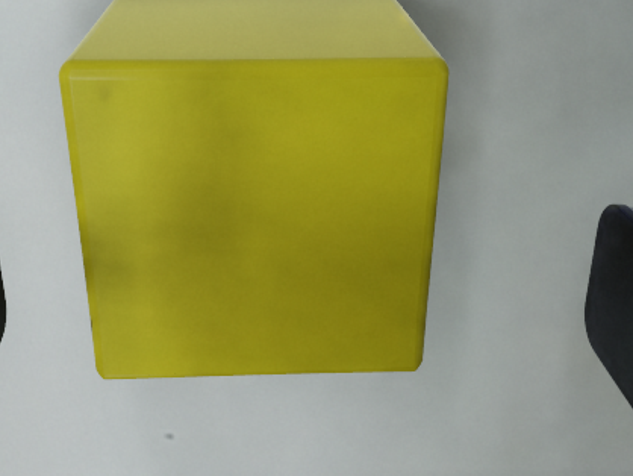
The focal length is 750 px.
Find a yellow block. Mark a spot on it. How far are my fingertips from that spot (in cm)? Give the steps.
Where the fingertips would meet: pixel (294, 223), depth ≈ 12.0 cm
Yellow block: pixel (224, 211), depth ≈ 10.1 cm
Forward = object depth - fingertip depth = 10.1 - 12.0 = -1.9 cm
Right of the fingertips ≈ -1.0 cm
Down from the fingertips ≈ -0.3 cm
Total distance = sqrt(forward^2 + right^2 + down^2) = sqrt((-1.9)^2 + (-1.0)^2 + (-0.3)^2) = 2.2 cm
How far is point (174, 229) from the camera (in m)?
0.101
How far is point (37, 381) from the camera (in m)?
0.172
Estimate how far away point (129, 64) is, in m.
0.093
